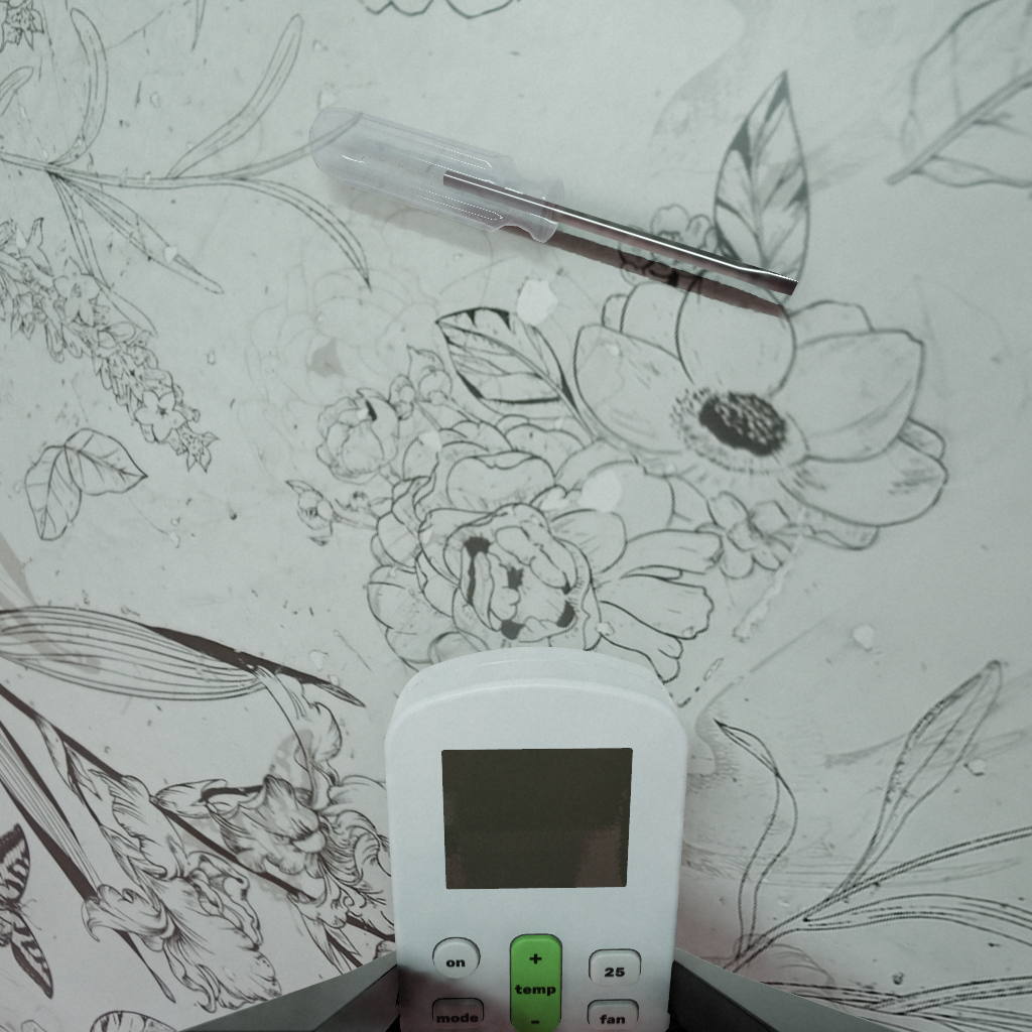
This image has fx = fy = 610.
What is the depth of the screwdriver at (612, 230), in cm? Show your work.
Actual size ≈ 13.3 cm
Endpoints: (309, 131), (793, 290)
Size in the image = √((793 − 309)² + (290 − 131)²) = 509 px
Distance = focal length × actual size / size in the image = 610 × 13.3 / 509 = 15.9 cm
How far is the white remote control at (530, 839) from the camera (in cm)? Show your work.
Actual size ≈ 5.6 cm
Endpoints: (389, 839), (682, 839)
Size in the image = 682 − 389 = 293 px
Distance = focal length × actual size / size in the image = 610 × 5.6 / 293 = 11.7 cm
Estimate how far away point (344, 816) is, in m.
0.230
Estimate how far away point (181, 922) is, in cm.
26.9
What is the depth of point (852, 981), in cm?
18.3
